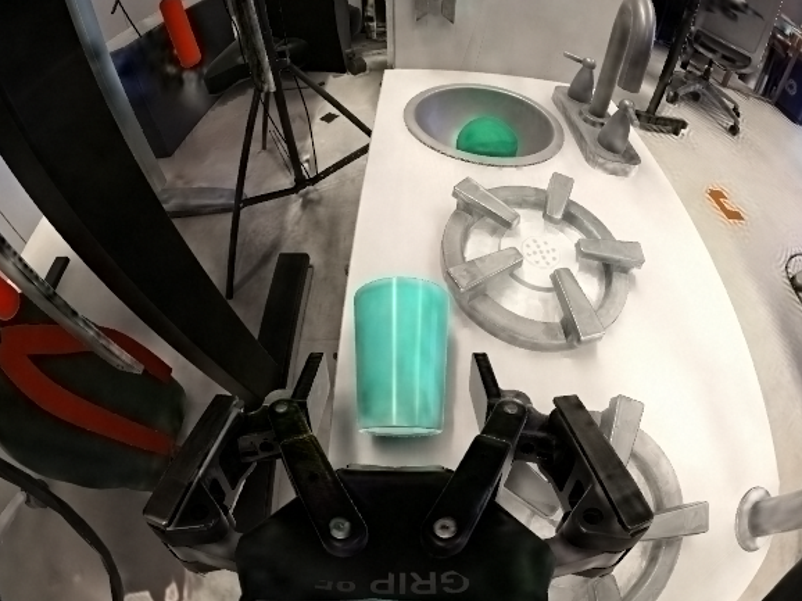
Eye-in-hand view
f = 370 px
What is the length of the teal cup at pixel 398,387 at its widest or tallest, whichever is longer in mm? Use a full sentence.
The maximum extent of the teal cup at pixel 398,387 is roughly 77 millimeters.
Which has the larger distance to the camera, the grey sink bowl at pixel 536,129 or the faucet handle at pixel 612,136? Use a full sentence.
In this photo, of the grey sink bowl at pixel 536,129 and the faucet handle at pixel 612,136, the more distant one is the grey sink bowl.
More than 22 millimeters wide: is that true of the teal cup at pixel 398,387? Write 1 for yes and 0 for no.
1
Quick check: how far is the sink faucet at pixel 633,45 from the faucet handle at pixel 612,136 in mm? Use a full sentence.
The estimated distance from the faucet handle at pixel 612,136 to the sink faucet at pixel 633,45 is 102 millimeters.
